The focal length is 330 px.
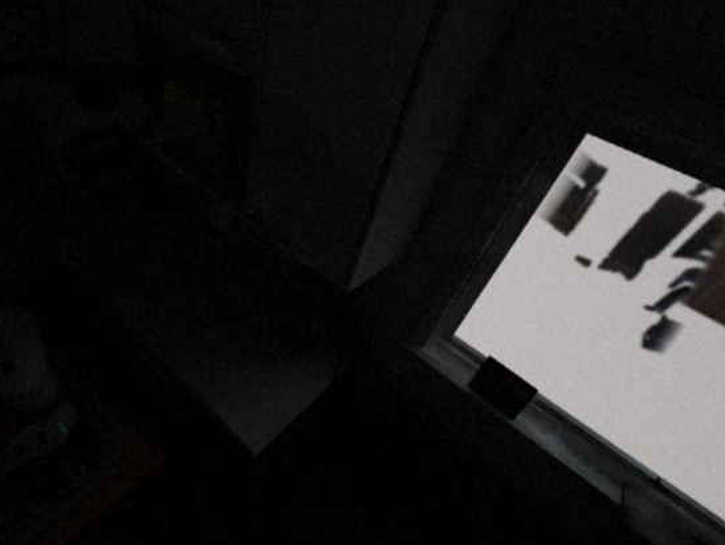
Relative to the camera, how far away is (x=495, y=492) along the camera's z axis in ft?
4.14

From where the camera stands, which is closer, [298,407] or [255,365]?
[298,407]

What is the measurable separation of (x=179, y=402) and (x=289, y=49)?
1.25 metres

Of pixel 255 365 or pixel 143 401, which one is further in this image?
pixel 143 401

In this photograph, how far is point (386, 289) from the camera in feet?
4.40

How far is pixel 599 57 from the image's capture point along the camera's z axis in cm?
73.8

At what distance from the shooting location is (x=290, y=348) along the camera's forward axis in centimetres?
135.9

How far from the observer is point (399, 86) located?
2.133 ft

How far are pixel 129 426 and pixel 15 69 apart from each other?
0.99m

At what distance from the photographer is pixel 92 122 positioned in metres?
0.69

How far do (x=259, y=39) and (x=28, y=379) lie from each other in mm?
927

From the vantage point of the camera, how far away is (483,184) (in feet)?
3.22

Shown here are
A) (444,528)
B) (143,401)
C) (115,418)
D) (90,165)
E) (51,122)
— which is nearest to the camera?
(51,122)

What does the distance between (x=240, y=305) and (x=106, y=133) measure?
0.86 m

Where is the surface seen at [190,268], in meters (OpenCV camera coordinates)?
(-0.783, -0.018, 1.551)

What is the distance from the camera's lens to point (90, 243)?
59.12 inches

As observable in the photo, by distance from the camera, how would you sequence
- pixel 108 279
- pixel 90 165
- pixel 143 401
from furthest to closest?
pixel 143 401 → pixel 108 279 → pixel 90 165

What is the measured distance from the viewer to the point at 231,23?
0.83 meters

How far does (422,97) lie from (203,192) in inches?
54.05

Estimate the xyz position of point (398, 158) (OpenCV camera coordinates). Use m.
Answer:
(0.082, -0.253, 0.731)

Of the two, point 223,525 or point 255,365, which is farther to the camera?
point 223,525

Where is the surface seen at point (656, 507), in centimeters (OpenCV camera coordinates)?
(97.0, 77.1, 104.0)

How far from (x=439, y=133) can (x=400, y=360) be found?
946mm
